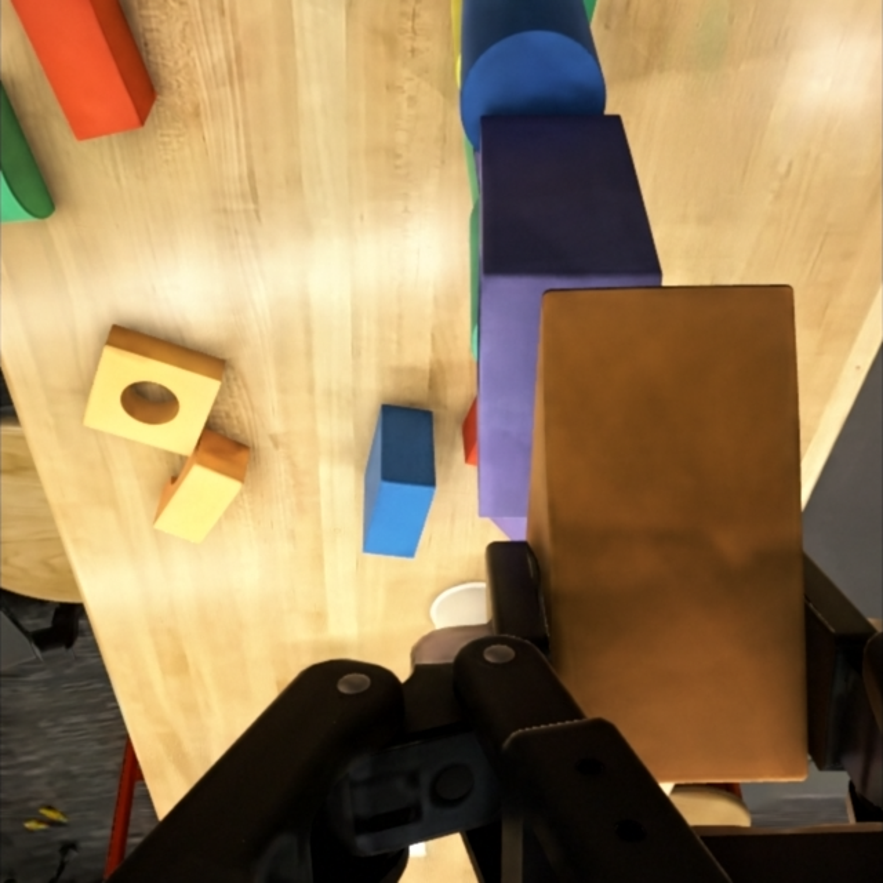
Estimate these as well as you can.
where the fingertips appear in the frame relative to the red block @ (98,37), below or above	below
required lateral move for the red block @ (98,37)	left
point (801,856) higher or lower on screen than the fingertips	lower
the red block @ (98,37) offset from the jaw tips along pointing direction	33 centimeters
